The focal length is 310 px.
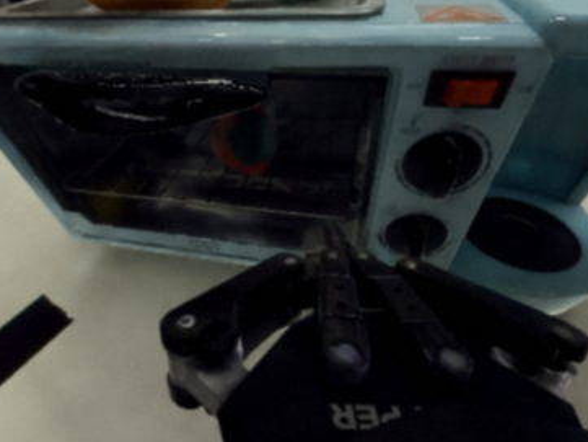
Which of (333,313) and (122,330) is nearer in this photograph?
(333,313)

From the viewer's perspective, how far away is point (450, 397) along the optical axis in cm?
7.4

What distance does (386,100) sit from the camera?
0.14 metres

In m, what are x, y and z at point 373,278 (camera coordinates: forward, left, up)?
(0.107, -0.027, -0.019)

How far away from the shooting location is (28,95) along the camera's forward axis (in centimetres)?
14.7

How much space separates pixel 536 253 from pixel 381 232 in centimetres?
13.3

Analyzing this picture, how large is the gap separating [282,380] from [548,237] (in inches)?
10.63

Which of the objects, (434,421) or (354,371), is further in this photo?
(354,371)

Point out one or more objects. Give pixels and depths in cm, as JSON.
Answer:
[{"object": "grey tray", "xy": [352, 0], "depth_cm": 20.0}]

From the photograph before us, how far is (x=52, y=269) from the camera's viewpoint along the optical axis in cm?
29.9

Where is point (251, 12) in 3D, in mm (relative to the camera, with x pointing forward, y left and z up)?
(143, 20, 100)

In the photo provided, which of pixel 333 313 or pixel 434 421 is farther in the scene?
pixel 333 313

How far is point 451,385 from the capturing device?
0.07 m

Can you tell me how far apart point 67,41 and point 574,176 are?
373 mm

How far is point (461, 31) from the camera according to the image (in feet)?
0.40

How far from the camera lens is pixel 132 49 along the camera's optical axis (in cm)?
14.3

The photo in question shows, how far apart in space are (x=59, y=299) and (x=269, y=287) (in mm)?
266

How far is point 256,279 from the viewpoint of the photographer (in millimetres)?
108
